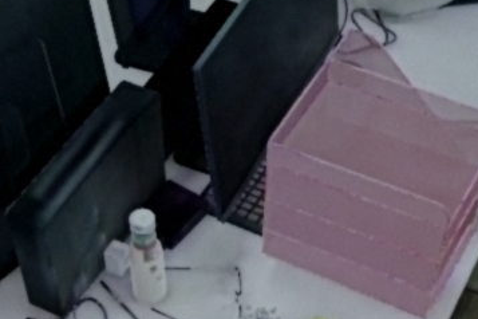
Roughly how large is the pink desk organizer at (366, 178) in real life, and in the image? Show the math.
Actual size ≈ 36.0 cm
Edges: (320, 275), (428, 91)
Size in pixels = √((428 − 320)² + (275 − 91)²) = 213 px
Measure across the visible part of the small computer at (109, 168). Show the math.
Actual size ≈ 38.0 cm
Edges: (24, 279), (160, 104)
Size in pixels = √((160 − 24)² + (279 − 104)²) = 222 px
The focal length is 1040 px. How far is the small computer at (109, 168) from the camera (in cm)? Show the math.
Distance = focal length × actual size / size in pixels = 1040 × 38.0 / 222 = 178.0 cm
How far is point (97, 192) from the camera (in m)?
1.701
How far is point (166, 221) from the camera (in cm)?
186.8
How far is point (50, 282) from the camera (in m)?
1.695
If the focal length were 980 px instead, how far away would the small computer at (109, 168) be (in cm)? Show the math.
Distance = focal length × actual size / size in pixels = 980 × 38.0 / 222 = 167.7 cm
